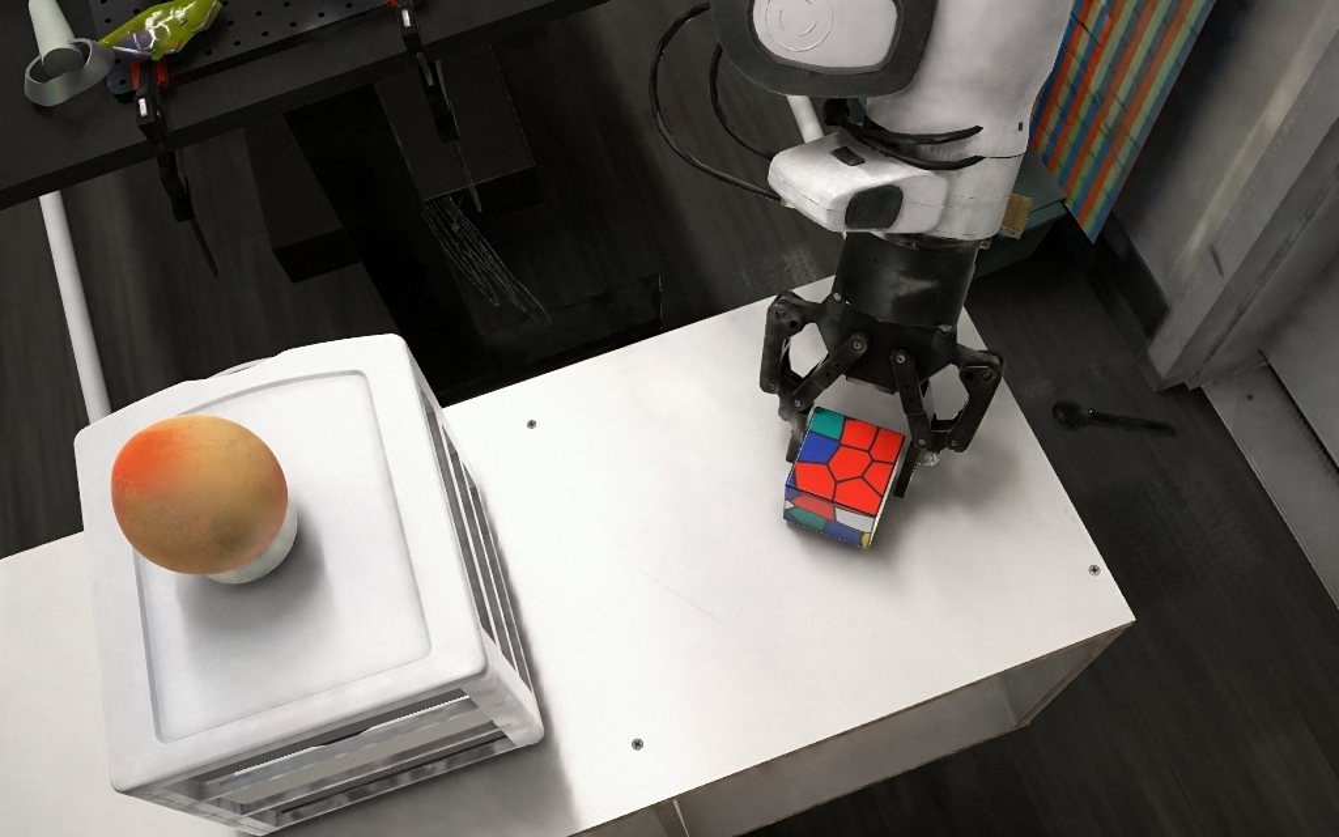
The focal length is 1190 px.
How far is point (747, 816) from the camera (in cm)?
97.6
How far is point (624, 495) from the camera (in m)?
0.780
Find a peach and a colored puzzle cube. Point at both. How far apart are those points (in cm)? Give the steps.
Peach: pixel (212, 481), depth ≈ 51.5 cm
Colored puzzle cube: pixel (823, 496), depth ≈ 70.9 cm
Difference across the image ≈ 28.9 cm
Depth difference = 70.9 - 51.5 = 19.4 cm
Straight-line distance = sqrt(difference across the image^2 + depth difference^2) = sqrt(28.9^2 + 19.4^2) = 34.8 cm
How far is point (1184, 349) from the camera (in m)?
1.592
